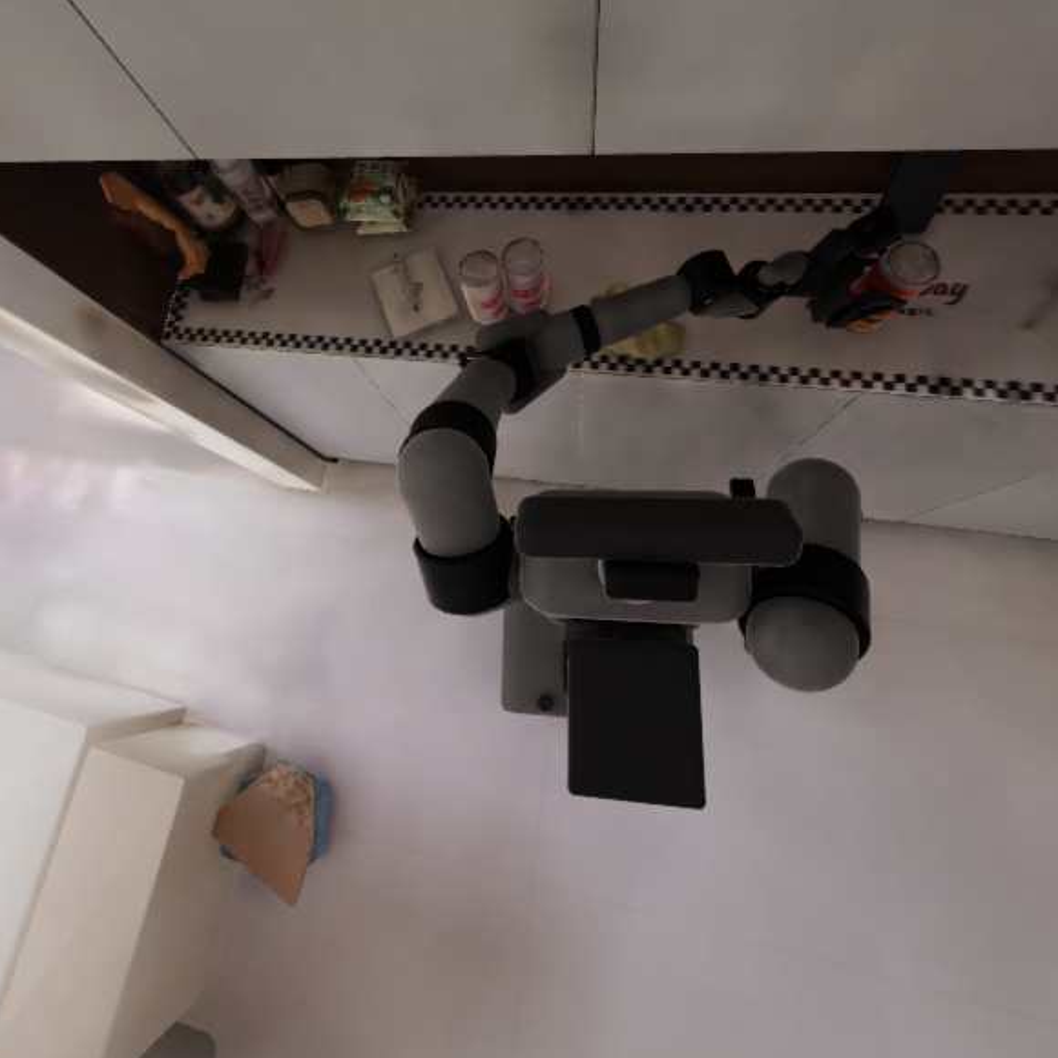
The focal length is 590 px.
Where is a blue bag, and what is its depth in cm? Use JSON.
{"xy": [261, 823], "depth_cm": 150.8}
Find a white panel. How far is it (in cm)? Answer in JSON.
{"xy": [690, 456], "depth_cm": 127.7}
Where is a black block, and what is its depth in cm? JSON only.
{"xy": [227, 274], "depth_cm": 111.5}
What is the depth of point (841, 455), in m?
1.118
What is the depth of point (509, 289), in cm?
93.3
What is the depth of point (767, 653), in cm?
47.1
